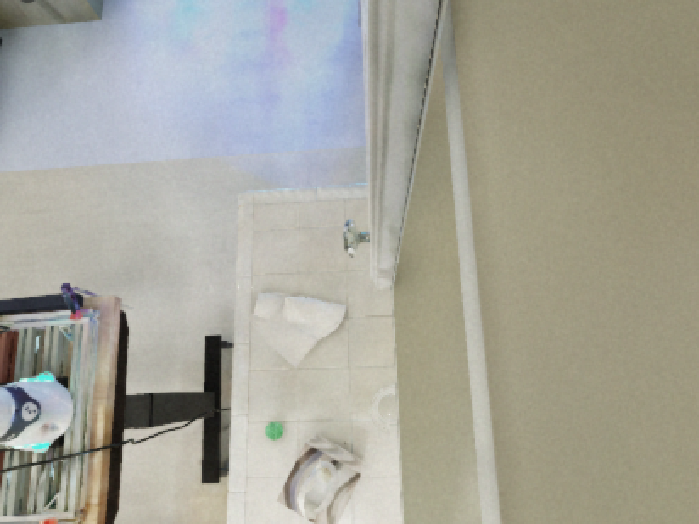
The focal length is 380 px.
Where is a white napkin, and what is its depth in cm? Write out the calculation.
Position in the image: (304, 324)
Edges: (274, 291), (321, 338)
Size in pixels = √((321 - 274)² + (338 - 291)²) = 66 px
Physical size ≈ 15.6 cm
Distance from the camera = focal length · physical size / size in pixels = 380 · 15.6 / 66 = 89.8 cm
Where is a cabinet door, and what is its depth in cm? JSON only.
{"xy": [401, 29], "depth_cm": 11.3}
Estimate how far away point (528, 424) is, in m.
0.09
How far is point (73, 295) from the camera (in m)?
0.96
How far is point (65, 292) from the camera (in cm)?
94.2
